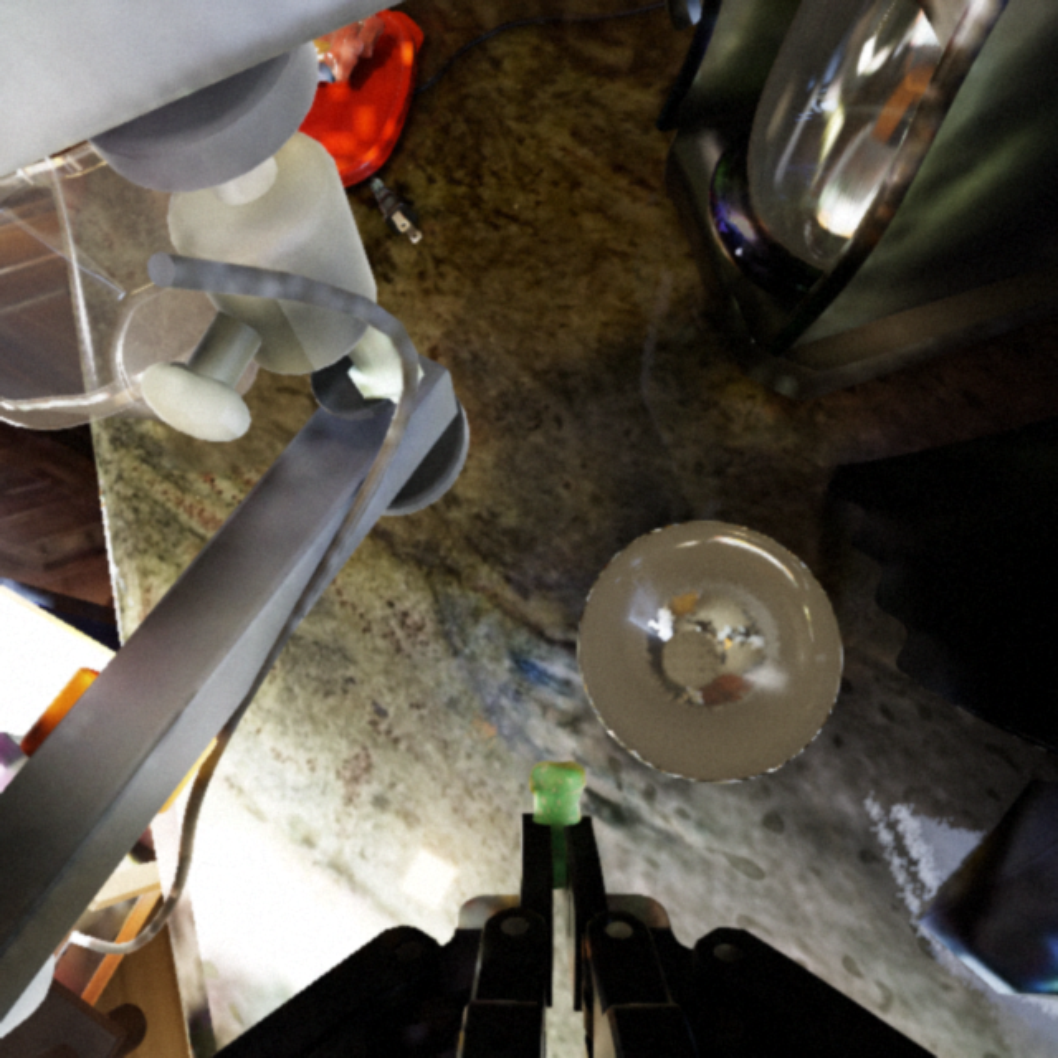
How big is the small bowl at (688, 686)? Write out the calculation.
True size ≈ 12.5 cm
Opposite edges: (577, 652), (842, 652)
Size in pixels = 842 − 577 = 265 px
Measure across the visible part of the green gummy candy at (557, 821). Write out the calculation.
True size ≈ 2.9 cm
Opposite edges: (557, 762), (557, 888)
Size in pixels = 888 − 762 = 126 px
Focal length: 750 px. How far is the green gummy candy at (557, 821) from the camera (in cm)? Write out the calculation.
Distance from the camera = focal length × true size ÷ size in pixels = 750 × 2.9 ÷ 126 = 17.3 cm
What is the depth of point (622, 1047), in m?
0.10
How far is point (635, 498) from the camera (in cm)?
43.2
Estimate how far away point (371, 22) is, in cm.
49.9
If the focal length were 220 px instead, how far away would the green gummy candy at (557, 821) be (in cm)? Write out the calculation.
Distance from the camera = focal length × true size ÷ size in pixels = 220 × 2.9 ÷ 126 = 5.1 cm
